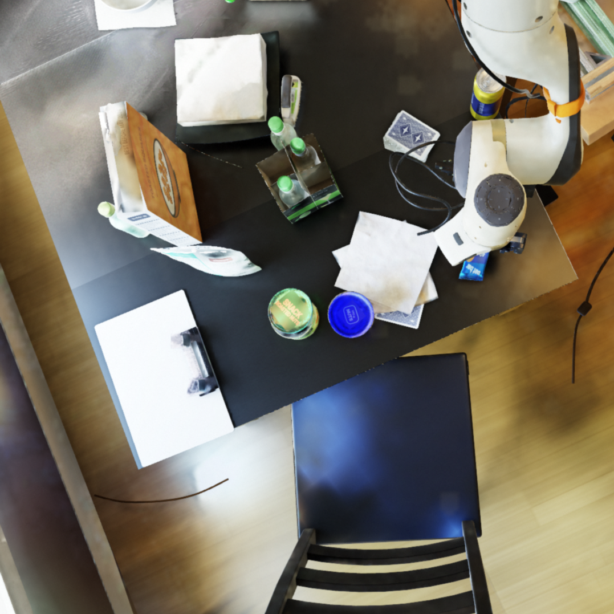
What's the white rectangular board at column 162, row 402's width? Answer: 20 cm.
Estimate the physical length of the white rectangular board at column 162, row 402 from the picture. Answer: 30 cm.
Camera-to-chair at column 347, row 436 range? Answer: 159 cm.
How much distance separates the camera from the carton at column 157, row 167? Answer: 121 cm.
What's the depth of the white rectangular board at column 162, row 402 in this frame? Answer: 135 cm.
